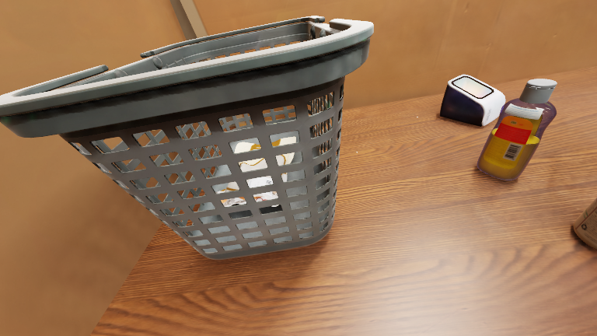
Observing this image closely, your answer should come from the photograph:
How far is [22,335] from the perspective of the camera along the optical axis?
22.4 cm

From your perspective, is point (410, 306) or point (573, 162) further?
point (573, 162)

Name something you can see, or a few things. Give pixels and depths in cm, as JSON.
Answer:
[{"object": "grey plastic basket", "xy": [133, 103], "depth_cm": 13.2}, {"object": "barcode scanner", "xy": [457, 104], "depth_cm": 52.1}]

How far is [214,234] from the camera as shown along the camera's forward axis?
263 millimetres

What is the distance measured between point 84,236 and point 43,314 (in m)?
0.091

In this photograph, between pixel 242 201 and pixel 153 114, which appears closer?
pixel 153 114

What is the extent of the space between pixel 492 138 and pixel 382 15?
417mm

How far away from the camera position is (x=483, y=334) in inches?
8.59

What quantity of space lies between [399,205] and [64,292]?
1.595 feet

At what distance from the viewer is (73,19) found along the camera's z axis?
322 millimetres

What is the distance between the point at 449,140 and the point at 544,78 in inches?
20.01

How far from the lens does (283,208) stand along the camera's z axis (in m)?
0.239

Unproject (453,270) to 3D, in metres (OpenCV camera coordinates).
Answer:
(0.199, 0.131, 0.271)

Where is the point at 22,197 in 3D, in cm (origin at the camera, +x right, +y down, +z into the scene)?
(-31.8, 3.4, 24.3)

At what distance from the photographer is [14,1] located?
0.259m

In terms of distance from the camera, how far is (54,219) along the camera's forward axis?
0.268 meters

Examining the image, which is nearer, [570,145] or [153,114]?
[153,114]

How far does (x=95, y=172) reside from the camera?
1.065ft
